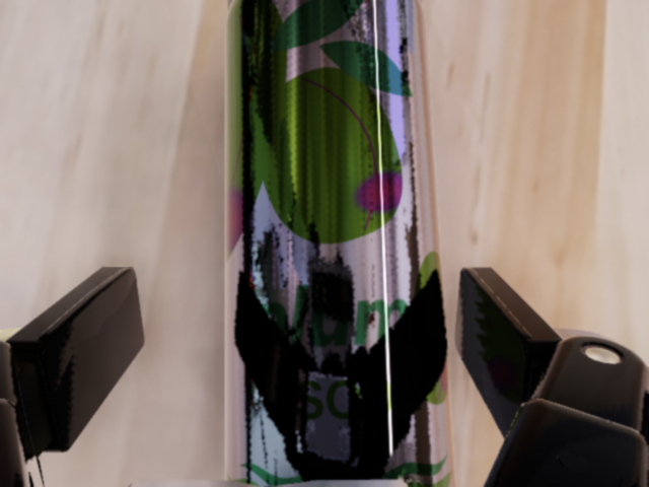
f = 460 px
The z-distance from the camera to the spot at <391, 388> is 8.7 centimeters.
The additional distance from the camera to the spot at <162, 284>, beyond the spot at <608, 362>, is 7.8 centimeters.
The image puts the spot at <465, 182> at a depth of 14.6 centimeters.
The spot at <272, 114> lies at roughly 9.6 centimeters from the camera.
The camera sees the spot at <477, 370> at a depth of 9.7 centimeters.
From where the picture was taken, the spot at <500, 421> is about 8.4 centimeters away.
